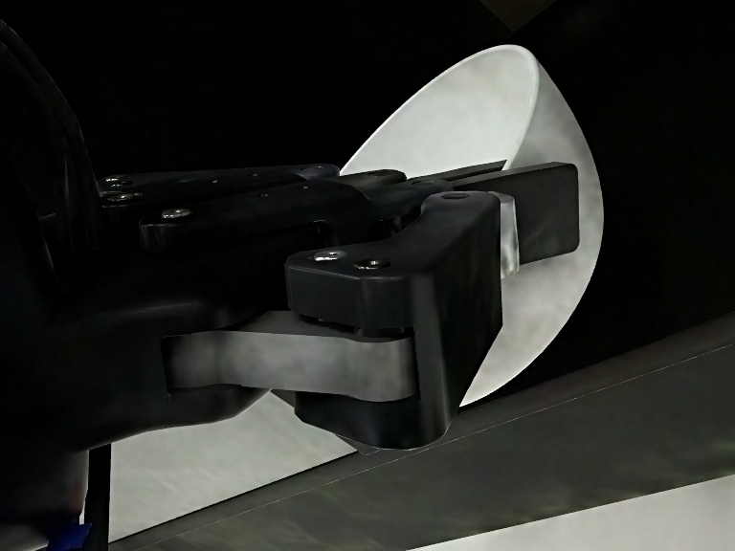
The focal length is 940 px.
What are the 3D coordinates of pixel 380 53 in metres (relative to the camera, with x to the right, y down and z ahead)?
(0.006, -0.107, 0.450)

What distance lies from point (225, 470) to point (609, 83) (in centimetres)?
23.8

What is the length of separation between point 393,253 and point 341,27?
31.9 centimetres

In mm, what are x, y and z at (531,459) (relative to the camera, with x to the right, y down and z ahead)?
(63, 71, 359)

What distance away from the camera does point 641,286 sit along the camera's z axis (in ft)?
0.971

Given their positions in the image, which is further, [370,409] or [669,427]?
[669,427]

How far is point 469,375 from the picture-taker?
0.155 m

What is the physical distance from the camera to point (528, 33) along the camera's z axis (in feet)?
1.676

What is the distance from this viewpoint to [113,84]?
346mm

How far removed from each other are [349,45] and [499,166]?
0.770ft

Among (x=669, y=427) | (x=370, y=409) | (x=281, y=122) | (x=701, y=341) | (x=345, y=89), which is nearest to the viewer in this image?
(x=370, y=409)

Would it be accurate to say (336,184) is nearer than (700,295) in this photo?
Yes

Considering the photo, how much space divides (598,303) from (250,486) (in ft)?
0.639

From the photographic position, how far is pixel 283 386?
0.141m

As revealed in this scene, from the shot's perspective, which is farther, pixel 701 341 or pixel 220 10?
pixel 220 10

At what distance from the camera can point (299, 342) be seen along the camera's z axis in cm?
13.8

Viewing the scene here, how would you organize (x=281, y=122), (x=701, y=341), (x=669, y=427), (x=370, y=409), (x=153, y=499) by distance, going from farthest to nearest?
(x=153, y=499)
(x=281, y=122)
(x=669, y=427)
(x=701, y=341)
(x=370, y=409)

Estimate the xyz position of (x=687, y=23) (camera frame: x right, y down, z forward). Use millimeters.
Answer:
(128, -101, 375)

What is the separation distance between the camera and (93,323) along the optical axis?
0.440ft

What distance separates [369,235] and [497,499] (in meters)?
0.228

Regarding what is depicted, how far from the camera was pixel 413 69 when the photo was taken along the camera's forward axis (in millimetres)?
462

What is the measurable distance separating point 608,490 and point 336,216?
0.229 m

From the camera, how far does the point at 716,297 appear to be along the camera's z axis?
0.265m
